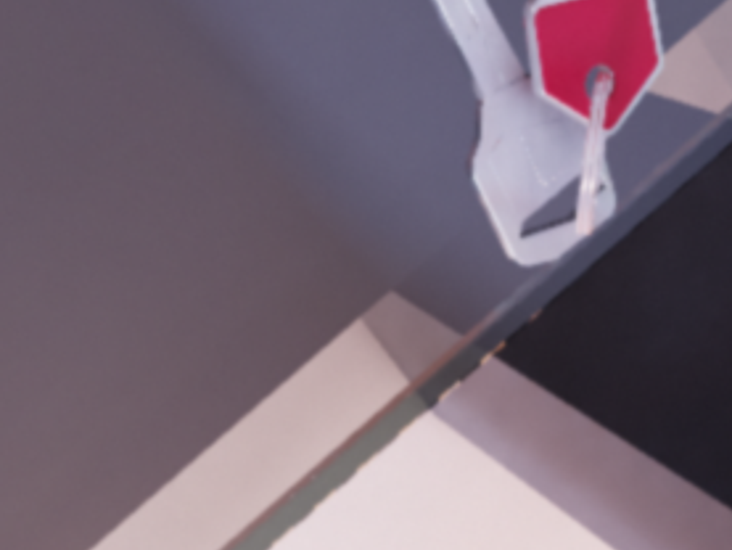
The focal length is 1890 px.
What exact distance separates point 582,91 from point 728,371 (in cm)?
42.7

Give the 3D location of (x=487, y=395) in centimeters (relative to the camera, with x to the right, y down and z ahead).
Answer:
(5.2, 5.2, 82.5)

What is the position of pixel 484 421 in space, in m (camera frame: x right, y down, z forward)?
(0.054, 0.067, 0.882)

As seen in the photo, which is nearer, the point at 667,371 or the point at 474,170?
the point at 474,170

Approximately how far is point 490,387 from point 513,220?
0.550 meters

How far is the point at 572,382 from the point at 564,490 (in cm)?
14.4

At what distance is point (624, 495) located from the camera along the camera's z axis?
739mm

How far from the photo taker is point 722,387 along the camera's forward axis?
0.661 metres

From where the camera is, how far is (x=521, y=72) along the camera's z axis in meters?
0.254

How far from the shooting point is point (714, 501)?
624 mm

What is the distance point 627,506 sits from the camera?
0.751 metres

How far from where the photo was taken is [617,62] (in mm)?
255

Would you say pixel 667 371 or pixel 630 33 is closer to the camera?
pixel 630 33

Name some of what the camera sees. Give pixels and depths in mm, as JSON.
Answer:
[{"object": "keys", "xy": [550, 144], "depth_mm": 258}]

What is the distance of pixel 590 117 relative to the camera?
243 mm

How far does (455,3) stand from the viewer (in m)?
0.247

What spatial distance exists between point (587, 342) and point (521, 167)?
471mm
